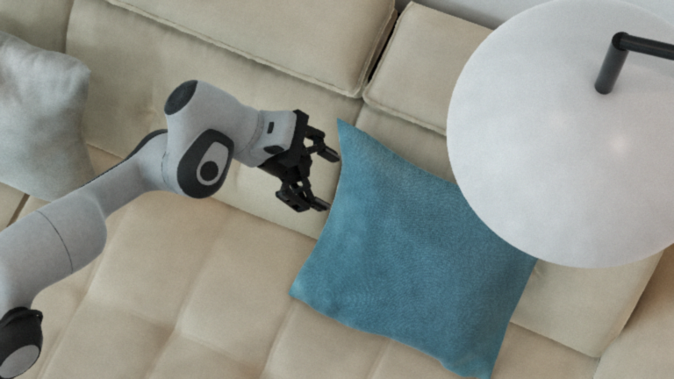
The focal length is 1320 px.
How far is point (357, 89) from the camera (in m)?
2.35
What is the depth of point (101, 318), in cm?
261.0
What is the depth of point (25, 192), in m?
2.64
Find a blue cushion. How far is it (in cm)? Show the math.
Pixel: (423, 232)
Edges: (328, 215), (519, 300)
Size in the image = sqrt((519 - 328)^2 + (300 - 215)^2) = 209 px
Real size ≈ 38.9 cm
Depth = focal length * real size / size in the image = 1320 * 38.9 / 209 = 245.7 cm
